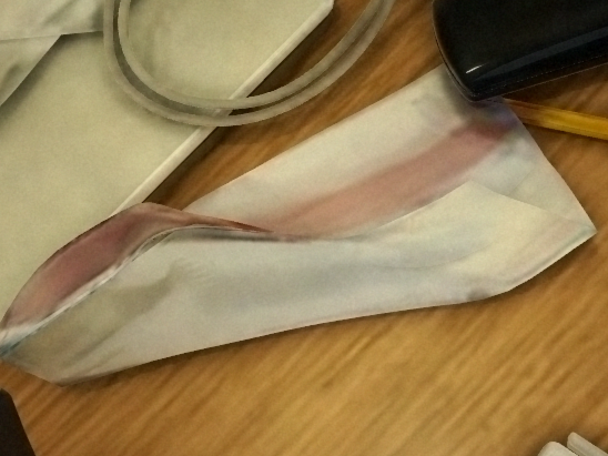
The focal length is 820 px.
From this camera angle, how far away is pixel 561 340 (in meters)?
0.30

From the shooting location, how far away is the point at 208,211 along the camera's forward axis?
0.35 metres

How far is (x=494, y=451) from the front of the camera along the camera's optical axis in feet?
0.95

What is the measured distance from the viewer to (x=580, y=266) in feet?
1.01

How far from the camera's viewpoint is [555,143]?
327 millimetres

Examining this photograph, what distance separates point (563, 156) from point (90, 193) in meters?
0.20

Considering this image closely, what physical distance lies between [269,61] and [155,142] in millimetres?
60

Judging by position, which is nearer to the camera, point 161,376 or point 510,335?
point 510,335

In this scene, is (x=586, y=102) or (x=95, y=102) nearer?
(x=586, y=102)

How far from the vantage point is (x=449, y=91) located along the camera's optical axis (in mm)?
337

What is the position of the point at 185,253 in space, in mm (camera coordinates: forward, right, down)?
(305, -44, 10)

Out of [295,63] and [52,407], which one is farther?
[295,63]

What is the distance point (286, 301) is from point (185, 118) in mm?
91

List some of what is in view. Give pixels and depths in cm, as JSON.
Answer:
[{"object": "crumpled white packaging", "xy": [416, 201], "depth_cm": 32.8}]

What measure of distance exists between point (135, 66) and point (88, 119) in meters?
0.04

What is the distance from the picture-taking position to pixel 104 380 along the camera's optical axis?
1.091 feet

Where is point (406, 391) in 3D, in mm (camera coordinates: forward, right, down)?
(305, 38, 61)

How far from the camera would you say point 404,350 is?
0.31m
